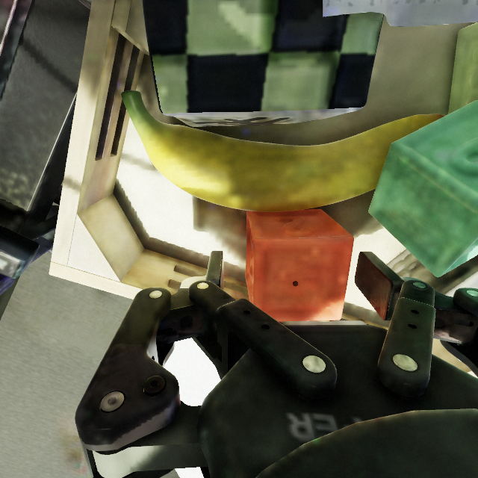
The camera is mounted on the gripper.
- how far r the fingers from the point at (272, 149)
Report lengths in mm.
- roughly 65 mm
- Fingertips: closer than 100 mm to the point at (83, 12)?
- no
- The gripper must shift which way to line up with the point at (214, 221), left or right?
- left
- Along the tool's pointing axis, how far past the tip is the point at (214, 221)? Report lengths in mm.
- roughly 32 mm
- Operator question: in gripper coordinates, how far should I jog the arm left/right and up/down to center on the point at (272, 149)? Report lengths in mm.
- 11 mm left and 64 mm up
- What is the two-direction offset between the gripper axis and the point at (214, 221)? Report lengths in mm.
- 46 mm left and 14 mm up
